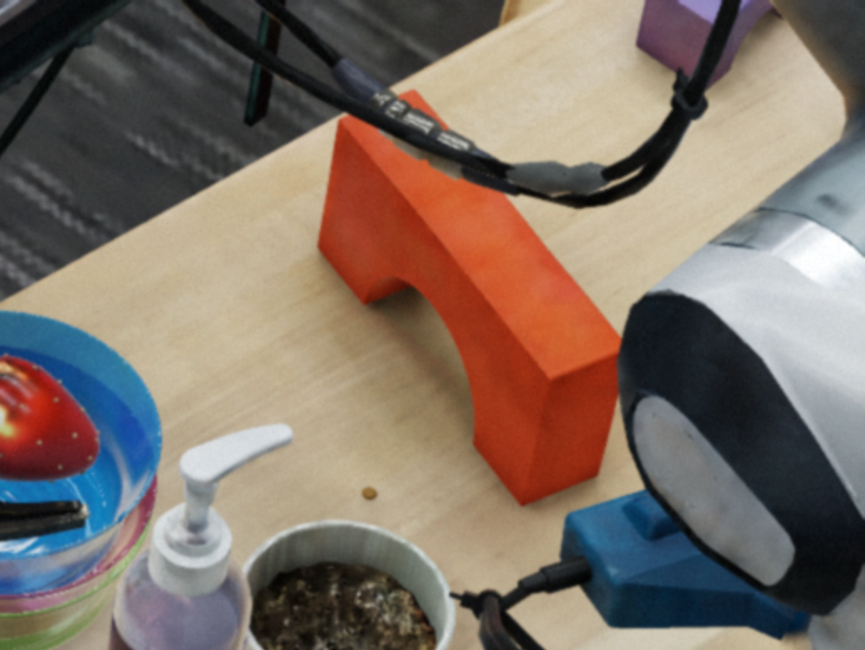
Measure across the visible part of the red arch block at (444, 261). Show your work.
Real size ≈ 16.5 cm
Edge pixels: (337, 125), (601, 460)
Size in the image = √((601 - 337)² + (460 - 125)²) = 427 px
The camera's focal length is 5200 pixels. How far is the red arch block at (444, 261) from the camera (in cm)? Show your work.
Distance = focal length × real size / size in the image = 5200 × 16.5 / 427 = 200.9 cm
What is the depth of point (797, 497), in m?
1.56
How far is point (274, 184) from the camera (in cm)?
208.4
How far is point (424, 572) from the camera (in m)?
1.90
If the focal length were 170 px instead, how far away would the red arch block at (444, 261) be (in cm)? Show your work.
Distance = focal length × real size / size in the image = 170 × 16.5 / 427 = 6.6 cm
